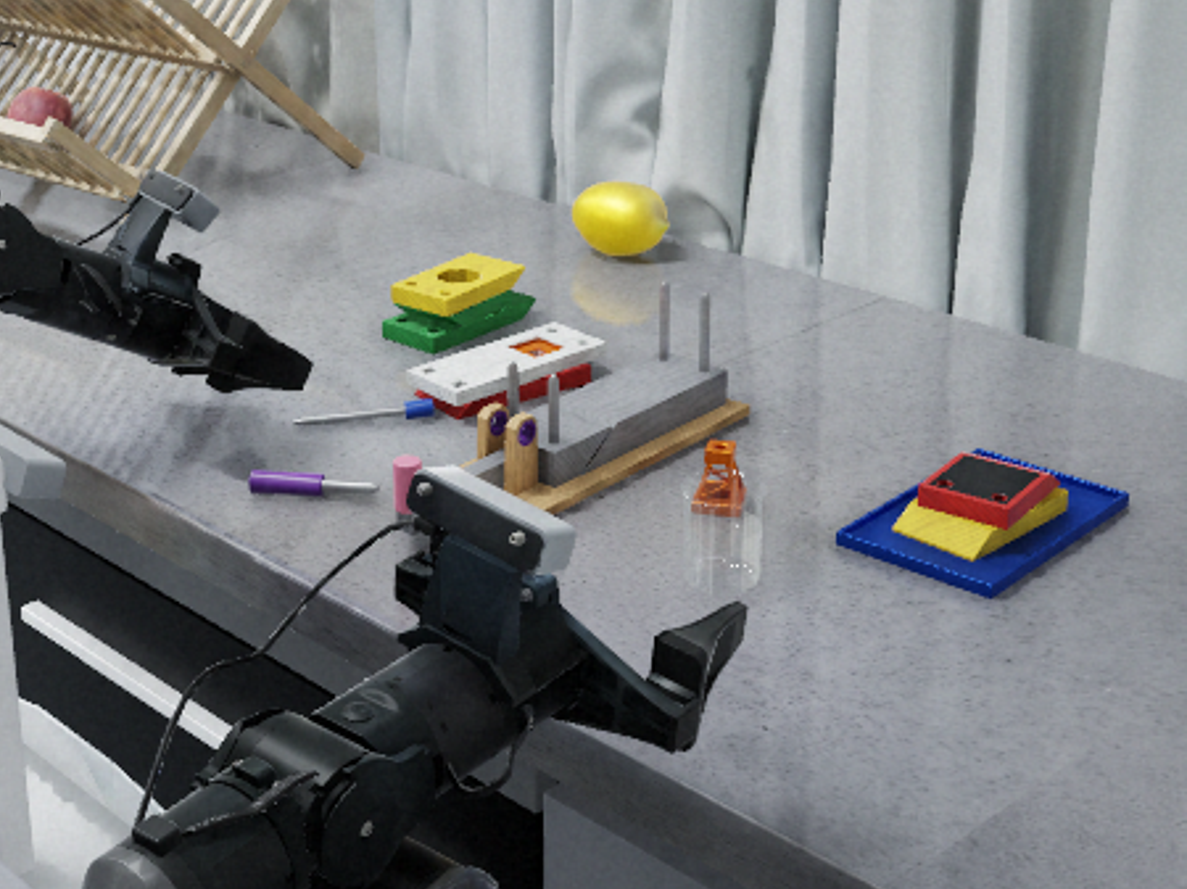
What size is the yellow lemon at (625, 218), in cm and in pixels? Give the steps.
Physical span ≈ 8.0 cm
Endpoints: (573, 218), (667, 218)
Apparent span = 667 − 573 = 94 px
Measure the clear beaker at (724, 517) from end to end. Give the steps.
Physical span ≈ 7.3 cm
Endpoints: (724, 470), (724, 596)
Apparent span = 596 − 470 = 126 px
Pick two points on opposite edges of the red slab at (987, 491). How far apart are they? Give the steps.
Physical span ≈ 6.1 cm
Endpoints: (931, 477), (1036, 503)
Apparent span = √((1036 − 931)² + (503 − 477)²) = 108 px
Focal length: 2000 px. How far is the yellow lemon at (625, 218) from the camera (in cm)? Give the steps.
Depth = focal length × physical span / apparent span = 2000 × 8.0 / 94 = 170.2 cm
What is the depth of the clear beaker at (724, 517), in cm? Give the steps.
Depth = focal length × physical span / apparent span = 2000 × 7.3 / 126 = 115.9 cm
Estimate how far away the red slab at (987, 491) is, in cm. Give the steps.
Depth = focal length × physical span / apparent span = 2000 × 6.1 / 108 = 113.0 cm
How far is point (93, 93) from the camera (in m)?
1.923
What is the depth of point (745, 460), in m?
1.306
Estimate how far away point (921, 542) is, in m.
1.177
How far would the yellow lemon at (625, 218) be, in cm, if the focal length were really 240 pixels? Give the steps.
Depth = focal length × physical span / apparent span = 240 × 8.0 / 94 = 20.4 cm
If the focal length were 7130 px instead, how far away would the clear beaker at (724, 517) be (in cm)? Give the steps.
Depth = focal length × physical span / apparent span = 7130 × 7.3 / 126 = 413.1 cm
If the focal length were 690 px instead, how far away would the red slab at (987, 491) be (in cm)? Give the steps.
Depth = focal length × physical span / apparent span = 690 × 6.1 / 108 = 39.0 cm
